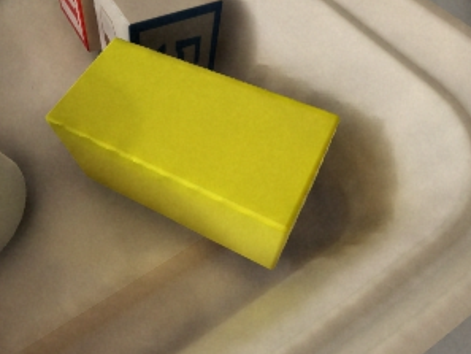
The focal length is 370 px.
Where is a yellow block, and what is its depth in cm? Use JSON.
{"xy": [145, 118], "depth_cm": 8.3}
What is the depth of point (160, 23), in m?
0.102
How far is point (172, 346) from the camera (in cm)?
9.0
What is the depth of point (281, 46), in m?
0.105
